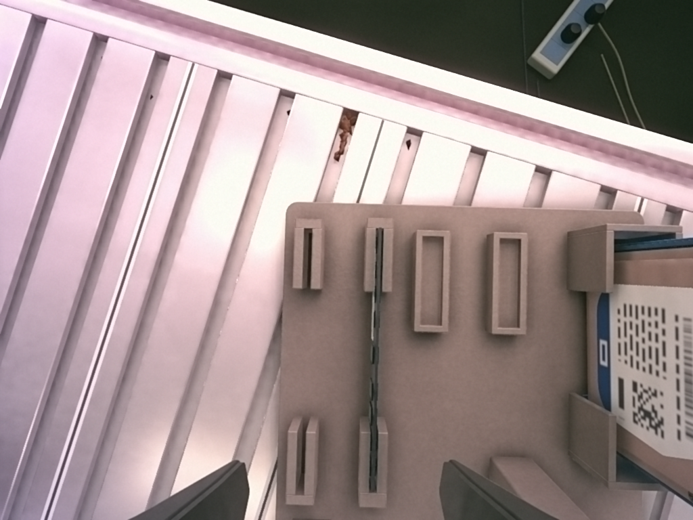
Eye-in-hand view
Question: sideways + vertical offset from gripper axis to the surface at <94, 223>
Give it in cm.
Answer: left 15 centimetres, down 1 centimetre

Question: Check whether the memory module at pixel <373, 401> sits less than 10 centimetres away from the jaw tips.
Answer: no

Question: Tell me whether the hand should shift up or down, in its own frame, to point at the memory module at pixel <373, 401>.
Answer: down

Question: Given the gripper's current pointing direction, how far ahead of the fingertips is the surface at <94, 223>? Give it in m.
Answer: roughly 0.17 metres

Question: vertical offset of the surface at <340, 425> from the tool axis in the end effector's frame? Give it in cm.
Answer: down 11 centimetres

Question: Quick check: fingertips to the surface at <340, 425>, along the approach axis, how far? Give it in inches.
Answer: roughly 4 inches

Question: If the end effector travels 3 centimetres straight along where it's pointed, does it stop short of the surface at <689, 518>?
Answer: yes

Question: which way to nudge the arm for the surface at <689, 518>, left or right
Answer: right

